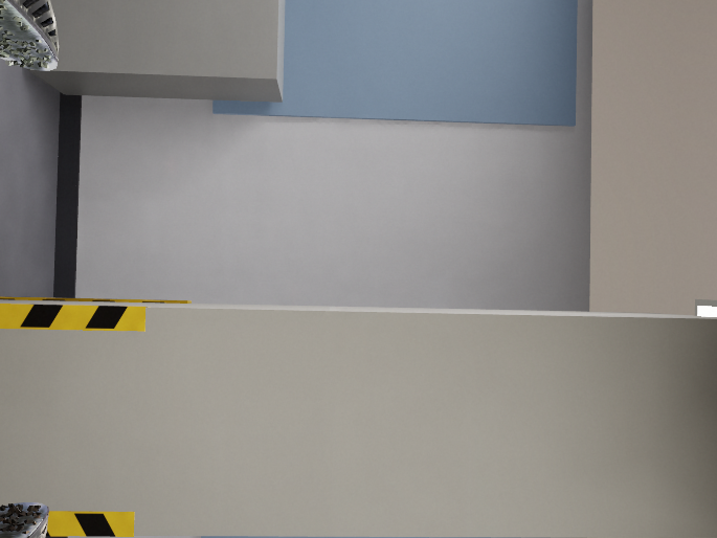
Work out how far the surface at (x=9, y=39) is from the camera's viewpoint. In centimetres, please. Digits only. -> 16
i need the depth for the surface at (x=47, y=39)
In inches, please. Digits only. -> 6
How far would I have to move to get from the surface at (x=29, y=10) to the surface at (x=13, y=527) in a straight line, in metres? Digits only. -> 0.10
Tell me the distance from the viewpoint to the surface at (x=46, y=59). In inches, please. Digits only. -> 7
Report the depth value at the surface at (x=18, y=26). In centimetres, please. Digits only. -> 16
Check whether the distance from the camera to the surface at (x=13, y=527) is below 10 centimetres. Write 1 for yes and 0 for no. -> 0
